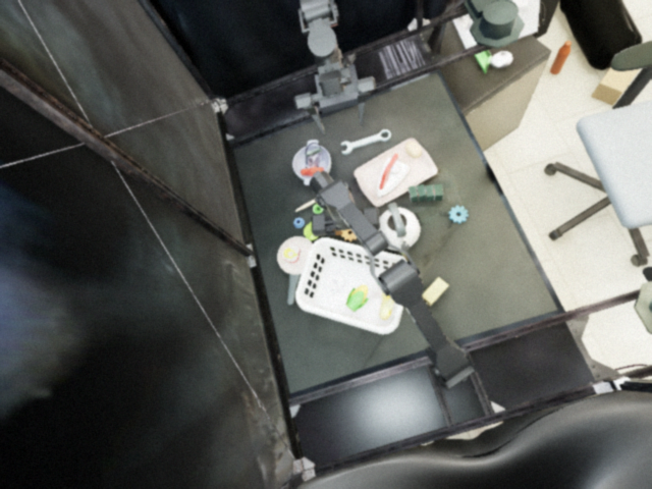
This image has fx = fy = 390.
The image puts the office chair located at (617, 138) at a depth of 55.0 in.
The segment joining the white toy iron located at (391, 168) and the pale yellow block located at (438, 289) has a length of 15.0 in.
From the viewpoint of this photo, the white toy iron located at (391, 168) is 45.3 in away.
Pixel (224, 83) appears at a camera distance of 52.1 in.
Of the orange bottle located at (559, 59) and the pale yellow block located at (438, 289), the camera is closer to the pale yellow block.
Between pixel (396, 183) and pixel (611, 321), the one closer to the camera is pixel (396, 183).
The z-distance from the camera to the white basket located at (351, 270) is 43.8 in.
